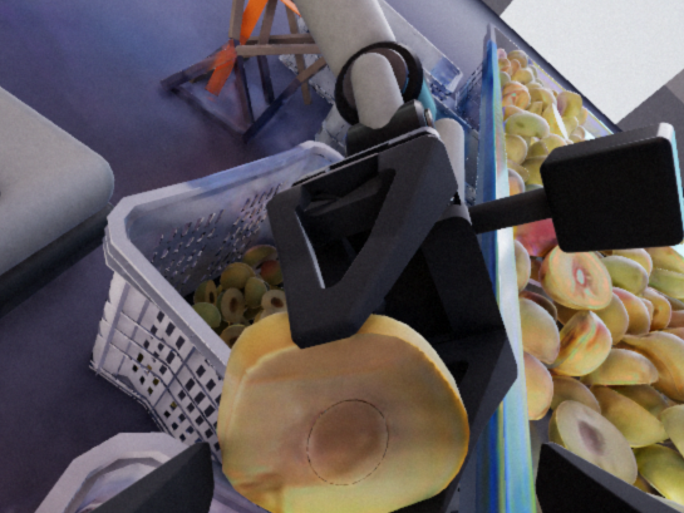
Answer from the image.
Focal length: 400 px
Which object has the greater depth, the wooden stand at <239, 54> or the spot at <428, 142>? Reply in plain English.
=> The wooden stand at <239, 54>, I'd say.
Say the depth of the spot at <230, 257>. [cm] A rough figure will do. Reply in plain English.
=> It's 67 cm away.
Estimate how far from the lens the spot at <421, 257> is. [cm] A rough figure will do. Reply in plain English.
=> Estimated at 18 cm.
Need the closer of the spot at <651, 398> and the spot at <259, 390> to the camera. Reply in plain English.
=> Pretty sure it's the spot at <259, 390>.
